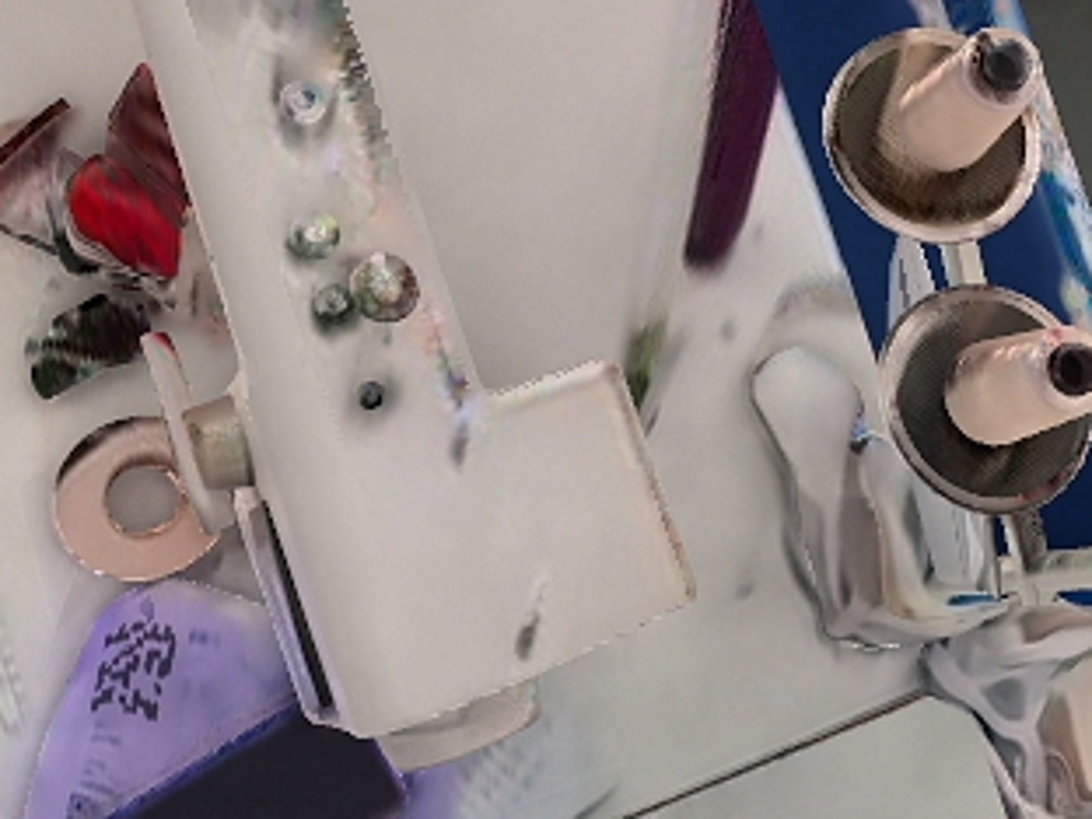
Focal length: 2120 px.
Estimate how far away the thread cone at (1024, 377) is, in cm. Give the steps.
Real span ≈ 4.7 cm
Edges: (1009, 336), (1044, 429)
Span in the image = sqrt((1044 - 1009)^2 + (429 - 336)^2) = 99 px
Distance from the camera = focal length * real span / span in the image = 2120 * 4.7 / 99 = 100.6 cm
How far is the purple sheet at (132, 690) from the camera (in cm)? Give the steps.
Real span ≈ 8.8 cm
Edges: (92, 623), (180, 769)
Span in the image = sqrt((180 - 92)^2 + (769 - 623)^2) = 170 px
Distance from the camera = focal length * real span / span in the image = 2120 * 8.8 / 170 = 109.7 cm
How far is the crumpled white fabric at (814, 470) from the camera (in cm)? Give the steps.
Real span ≈ 18.3 cm
Edges: (751, 378), (930, 639)
Span in the image = sqrt((930 - 751)^2 + (639 - 378)^2) = 316 px
Distance from the camera = focal length * real span / span in the image = 2120 * 18.3 / 316 = 122.8 cm
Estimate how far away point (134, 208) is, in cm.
108.0
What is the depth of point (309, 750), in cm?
110.1
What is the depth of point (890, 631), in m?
1.23
